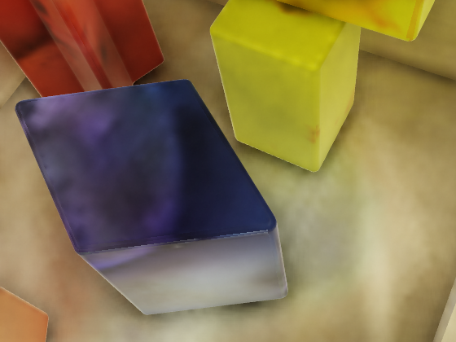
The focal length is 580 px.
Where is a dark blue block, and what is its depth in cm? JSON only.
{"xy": [155, 200], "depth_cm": 8.8}
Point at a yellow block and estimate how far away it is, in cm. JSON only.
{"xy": [294, 61], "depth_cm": 10.0}
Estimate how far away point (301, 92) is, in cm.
10.6
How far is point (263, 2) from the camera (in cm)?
10.7
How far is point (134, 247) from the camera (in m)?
0.09
